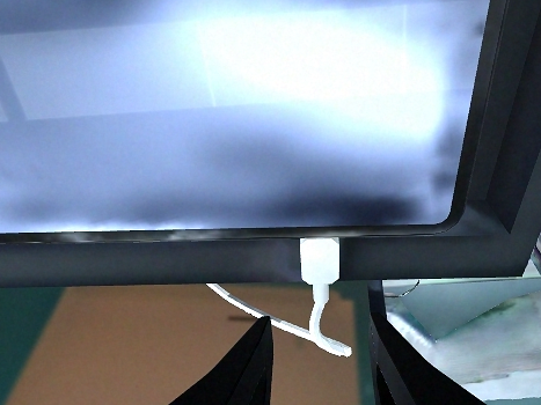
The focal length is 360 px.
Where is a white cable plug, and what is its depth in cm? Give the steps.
Location: (326, 263)
Endpoints: (301, 270), (339, 270)
Apparent size = 339 - 301 = 38 px
Real size ≈ 1.3 cm
Depth = focal length × real size / apparent size = 360 × 1.3 / 38 = 12.3 cm
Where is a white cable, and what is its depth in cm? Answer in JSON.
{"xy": [313, 330], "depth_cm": 13.3}
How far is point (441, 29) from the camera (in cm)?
8.3
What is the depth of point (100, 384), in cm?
33.4
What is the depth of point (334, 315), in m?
0.41
